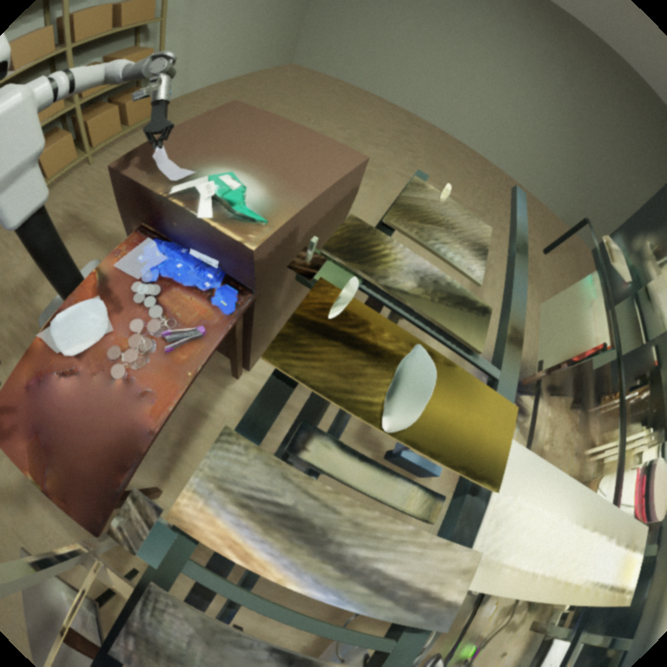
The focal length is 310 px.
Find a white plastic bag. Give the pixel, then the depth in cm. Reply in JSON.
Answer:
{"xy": [75, 323], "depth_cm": 64.9}

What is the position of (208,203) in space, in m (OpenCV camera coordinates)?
(-0.332, -0.345, 0.724)

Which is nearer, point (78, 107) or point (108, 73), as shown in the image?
point (108, 73)

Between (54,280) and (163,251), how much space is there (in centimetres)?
48.8

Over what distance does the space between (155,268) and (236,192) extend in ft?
1.112

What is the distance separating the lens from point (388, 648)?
1.176ft

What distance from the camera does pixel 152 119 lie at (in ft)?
1.981

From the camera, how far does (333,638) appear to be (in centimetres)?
35.4

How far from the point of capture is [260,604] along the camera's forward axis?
36.1 centimetres

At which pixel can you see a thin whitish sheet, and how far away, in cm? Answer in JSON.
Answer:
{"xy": [168, 166], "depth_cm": 71.4}

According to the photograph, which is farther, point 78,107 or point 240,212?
point 78,107

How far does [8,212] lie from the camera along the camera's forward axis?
44.3 centimetres

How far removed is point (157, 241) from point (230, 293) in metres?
0.320

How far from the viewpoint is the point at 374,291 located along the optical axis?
2.283ft

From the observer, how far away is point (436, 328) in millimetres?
701

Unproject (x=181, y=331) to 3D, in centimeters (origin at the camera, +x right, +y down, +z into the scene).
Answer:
(-39.5, -0.6, 73.2)

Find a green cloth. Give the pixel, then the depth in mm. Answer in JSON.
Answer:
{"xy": [230, 194], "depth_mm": 719}

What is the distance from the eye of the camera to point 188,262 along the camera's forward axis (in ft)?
2.750

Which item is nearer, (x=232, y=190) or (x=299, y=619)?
(x=299, y=619)

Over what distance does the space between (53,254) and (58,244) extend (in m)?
0.038
